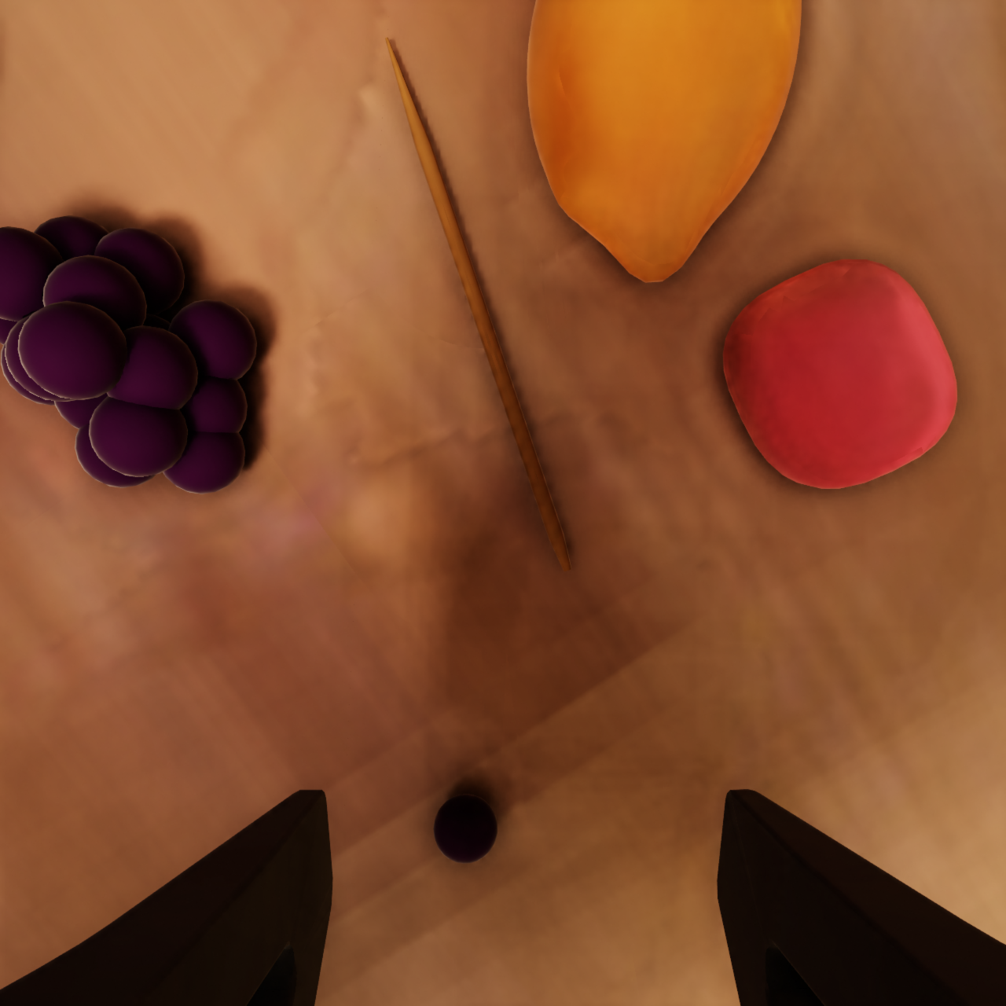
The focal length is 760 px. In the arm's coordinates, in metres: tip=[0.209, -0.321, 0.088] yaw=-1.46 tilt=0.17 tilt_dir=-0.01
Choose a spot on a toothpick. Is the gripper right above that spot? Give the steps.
Toothpick: pixel (437, 188)
Going straight down, the gripper lands at: (515, 727)
Error right in the picture: about -0.010 m
Error up in the picture: about 0.075 m
Picture right, in the arm's axes = (cos(yaw), sin(yaw)) = (cos(-1.46), sin(-1.46)) = (0.111, -0.994)
Picture up, in the arm's axes = (-sin(yaw), cos(yaw)) = (0.994, 0.111)
Move = error right * picture right + error up * picture up = -0.010 * (0.111, -0.994) + 0.075 * (0.994, 0.111) = (0.073, 0.018) m
New position = tip + move = (0.209, -0.321) + (0.073, 0.018) = (0.282, -0.303) m
Length of the move = sqrt(0.073^2 + 0.018^2) = 0.075 m
Lined up (within 0.02 m)? 0.075 >= 0.02, so no
